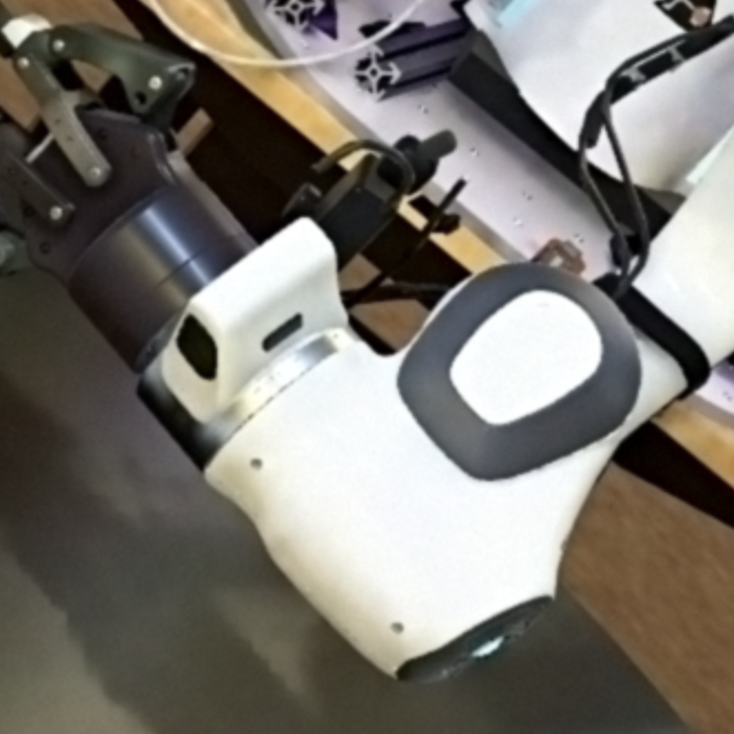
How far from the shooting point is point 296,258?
1496 mm

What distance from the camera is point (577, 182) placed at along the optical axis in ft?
7.225

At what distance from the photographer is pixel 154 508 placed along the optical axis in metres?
1.809

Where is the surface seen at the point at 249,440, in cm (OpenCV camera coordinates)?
(-4.8, 3.0, 152.6)

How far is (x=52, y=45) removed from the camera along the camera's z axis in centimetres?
157.1

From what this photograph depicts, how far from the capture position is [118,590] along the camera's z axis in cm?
173.7

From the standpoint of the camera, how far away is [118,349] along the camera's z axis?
1566mm

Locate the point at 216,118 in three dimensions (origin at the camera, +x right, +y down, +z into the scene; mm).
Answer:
(-87, -143, 2153)

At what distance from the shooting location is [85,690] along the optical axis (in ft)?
5.451

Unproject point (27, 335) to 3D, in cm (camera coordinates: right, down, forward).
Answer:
(-16.7, -1.5, 184.6)

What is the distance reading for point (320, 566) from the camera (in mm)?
1523

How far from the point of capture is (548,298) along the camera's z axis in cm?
155.7
